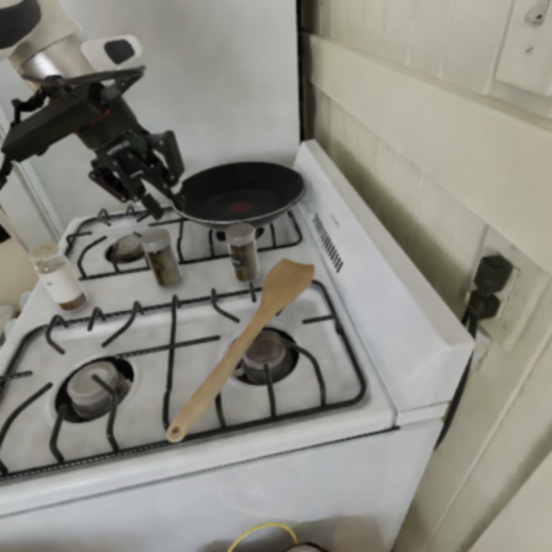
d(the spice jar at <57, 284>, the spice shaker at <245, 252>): 11.1 inches.
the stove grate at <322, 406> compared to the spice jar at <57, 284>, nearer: The stove grate.
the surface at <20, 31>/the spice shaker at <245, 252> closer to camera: The surface at <20, 31>.
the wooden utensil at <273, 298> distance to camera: 19.7 inches.
